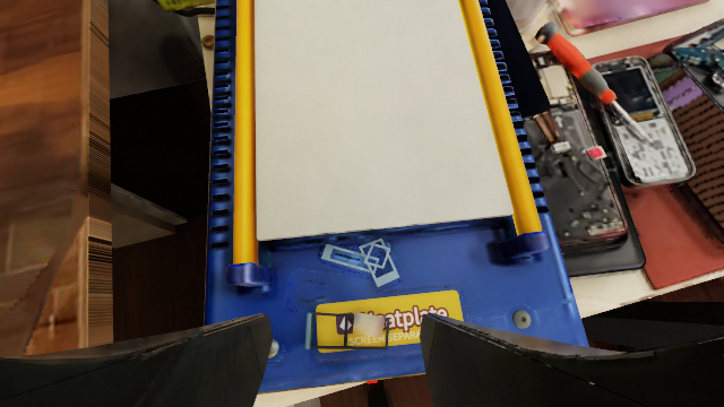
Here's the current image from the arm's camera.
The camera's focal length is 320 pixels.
What's the depth of the orange grey screwdriver near x=546, y=32 in this frame in cm?
Answer: 25.4cm
Estimate, in the real 3D scene, the distance from the point at x=316, y=24 to the point at x=430, y=256. (in cm)
Answer: 13.4cm
Find which of the point at x=316, y=24 and the point at x=579, y=122 lies farther from the camera.
Answer: the point at x=579, y=122
Depth estimate for the open phone near x=664, y=156, please. (in cm)
Answer: 24.1cm
I want to know how far the point at x=258, y=76 is from the camera. (in cm)
Answer: 15.8cm
distance camera the point at x=430, y=256
(in cm)
Answer: 15.3cm
What's the camera depth reading for the point at x=284, y=243 in cm?
Answer: 15.4cm
